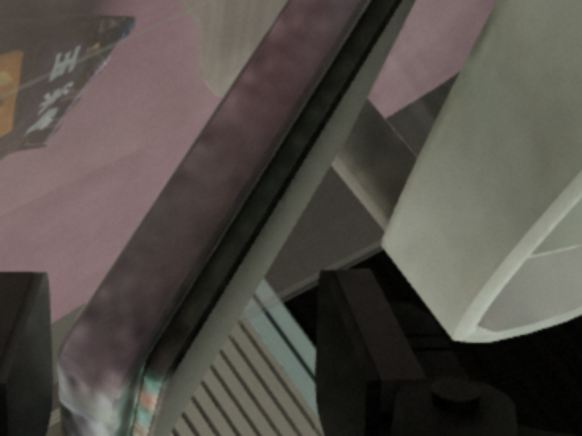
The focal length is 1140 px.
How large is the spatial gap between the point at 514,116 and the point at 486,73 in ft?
0.037

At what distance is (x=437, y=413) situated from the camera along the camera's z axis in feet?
0.383

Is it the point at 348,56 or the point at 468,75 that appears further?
the point at 468,75

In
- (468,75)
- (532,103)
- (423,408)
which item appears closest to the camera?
(423,408)

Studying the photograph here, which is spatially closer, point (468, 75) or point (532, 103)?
point (532, 103)

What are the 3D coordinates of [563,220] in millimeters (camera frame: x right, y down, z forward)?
(51, 0, 219)

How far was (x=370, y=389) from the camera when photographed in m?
0.126

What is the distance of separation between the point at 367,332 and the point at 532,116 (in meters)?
0.050

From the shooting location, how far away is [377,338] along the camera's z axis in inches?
5.34

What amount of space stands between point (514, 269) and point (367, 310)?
2.48 inches

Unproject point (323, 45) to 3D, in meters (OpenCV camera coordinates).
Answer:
(0.005, -0.024, 0.161)

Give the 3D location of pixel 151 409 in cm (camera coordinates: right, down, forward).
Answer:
(-2.0, 2.7, 16.3)

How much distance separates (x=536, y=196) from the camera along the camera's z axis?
172 mm

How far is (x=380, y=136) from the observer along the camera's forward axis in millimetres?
282

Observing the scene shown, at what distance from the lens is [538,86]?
0.541ft

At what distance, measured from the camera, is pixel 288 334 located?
1.245 metres

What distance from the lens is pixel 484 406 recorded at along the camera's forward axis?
11.8 cm

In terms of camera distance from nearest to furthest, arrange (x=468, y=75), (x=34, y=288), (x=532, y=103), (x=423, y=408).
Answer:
(x=423, y=408) → (x=34, y=288) → (x=532, y=103) → (x=468, y=75)

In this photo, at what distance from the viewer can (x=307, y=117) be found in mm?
161

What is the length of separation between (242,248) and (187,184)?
0.012 metres

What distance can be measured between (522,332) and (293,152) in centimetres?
13.3

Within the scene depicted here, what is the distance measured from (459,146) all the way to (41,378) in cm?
8.8
